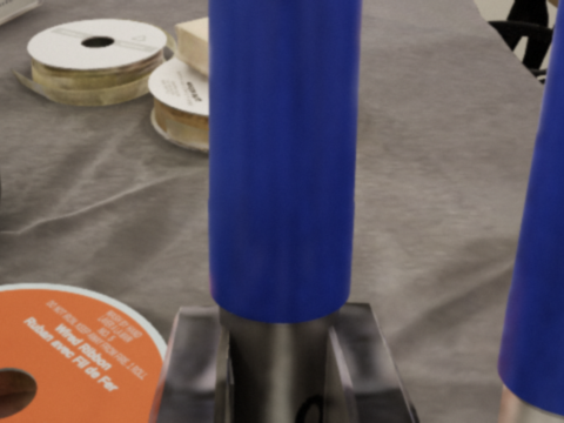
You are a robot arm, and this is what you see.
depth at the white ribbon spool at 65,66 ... 44.4cm
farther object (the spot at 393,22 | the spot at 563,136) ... the spot at 393,22
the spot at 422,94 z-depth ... 46.9cm
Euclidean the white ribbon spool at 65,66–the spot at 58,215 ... 12.6cm
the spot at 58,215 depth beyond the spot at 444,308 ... 5.4cm
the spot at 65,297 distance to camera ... 26.1cm
